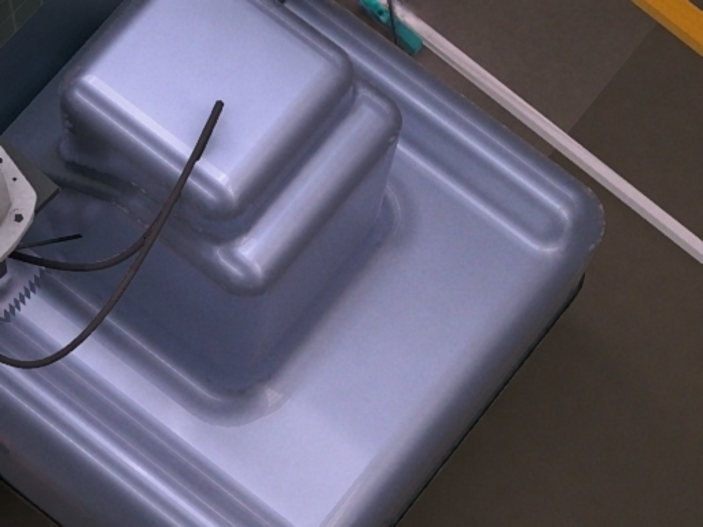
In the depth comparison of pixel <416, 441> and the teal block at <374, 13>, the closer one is pixel <416, 441>.
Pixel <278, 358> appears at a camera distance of 8.3 feet.
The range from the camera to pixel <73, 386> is 8.2 feet.
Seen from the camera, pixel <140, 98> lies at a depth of 7.2 feet.
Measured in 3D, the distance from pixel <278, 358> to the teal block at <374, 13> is 2.3 feet.
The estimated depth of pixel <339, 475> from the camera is 8.2 feet.
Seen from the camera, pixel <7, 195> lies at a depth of 7.1 feet.
